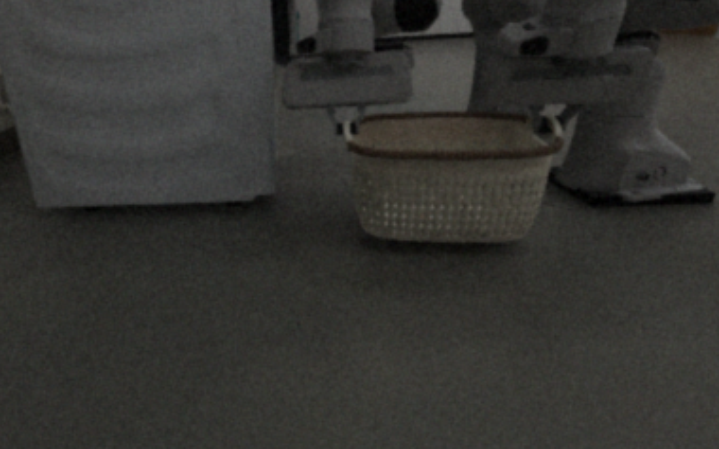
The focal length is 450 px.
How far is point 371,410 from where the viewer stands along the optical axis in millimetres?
452

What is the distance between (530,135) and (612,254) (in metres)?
0.207

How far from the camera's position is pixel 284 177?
102.5 centimetres

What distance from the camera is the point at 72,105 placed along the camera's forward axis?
0.697 meters

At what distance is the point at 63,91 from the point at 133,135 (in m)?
0.142

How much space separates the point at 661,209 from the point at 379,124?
50.8 centimetres

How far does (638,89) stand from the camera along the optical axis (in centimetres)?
69.0

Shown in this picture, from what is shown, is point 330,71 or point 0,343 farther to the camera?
point 330,71

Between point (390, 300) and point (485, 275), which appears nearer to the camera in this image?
point (390, 300)

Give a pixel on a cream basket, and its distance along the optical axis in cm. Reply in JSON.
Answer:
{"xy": [396, 169], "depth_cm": 64.8}

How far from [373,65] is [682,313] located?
1.623ft

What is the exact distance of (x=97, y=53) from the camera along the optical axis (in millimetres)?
671

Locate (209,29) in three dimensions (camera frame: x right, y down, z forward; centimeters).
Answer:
(-26.1, -32.9, 69.3)

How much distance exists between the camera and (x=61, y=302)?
1.801ft

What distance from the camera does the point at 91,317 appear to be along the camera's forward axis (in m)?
0.528

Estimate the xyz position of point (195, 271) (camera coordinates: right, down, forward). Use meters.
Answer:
(-0.257, 0.069, 0.642)

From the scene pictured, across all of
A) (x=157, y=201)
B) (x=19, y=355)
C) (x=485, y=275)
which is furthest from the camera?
(x=157, y=201)

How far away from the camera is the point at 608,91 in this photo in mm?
687
